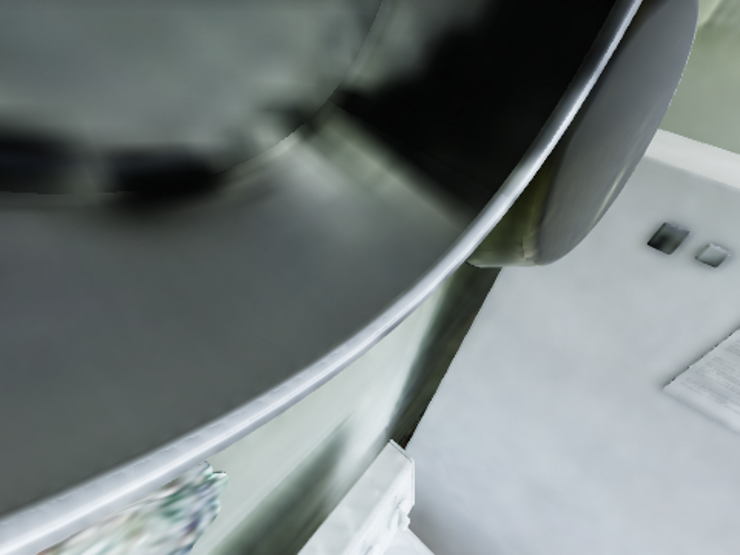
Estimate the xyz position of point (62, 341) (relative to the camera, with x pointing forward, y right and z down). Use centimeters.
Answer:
(5.8, -5.0, 1.1)

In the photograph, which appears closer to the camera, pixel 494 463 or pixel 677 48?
pixel 677 48

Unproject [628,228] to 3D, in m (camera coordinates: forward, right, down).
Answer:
(0.372, 0.338, -0.064)

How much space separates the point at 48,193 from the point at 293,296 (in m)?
0.063

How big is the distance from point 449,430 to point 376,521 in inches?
14.39

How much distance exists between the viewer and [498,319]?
21.88 inches

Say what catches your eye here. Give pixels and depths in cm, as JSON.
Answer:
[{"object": "small dark grey square", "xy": [672, 238], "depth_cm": 33.9}]

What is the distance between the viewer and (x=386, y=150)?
0.101 m

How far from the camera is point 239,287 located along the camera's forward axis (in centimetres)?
7.7

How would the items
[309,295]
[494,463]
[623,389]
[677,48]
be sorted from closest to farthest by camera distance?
[309,295] < [677,48] < [623,389] < [494,463]

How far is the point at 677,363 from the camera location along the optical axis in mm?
390

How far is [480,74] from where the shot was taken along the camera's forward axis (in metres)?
0.092

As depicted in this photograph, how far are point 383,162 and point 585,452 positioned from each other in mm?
695

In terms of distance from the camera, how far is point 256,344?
68 mm

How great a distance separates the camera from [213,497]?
0.950 ft

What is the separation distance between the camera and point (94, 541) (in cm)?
22.9

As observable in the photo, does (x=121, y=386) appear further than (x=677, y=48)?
No

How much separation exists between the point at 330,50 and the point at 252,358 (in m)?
0.105
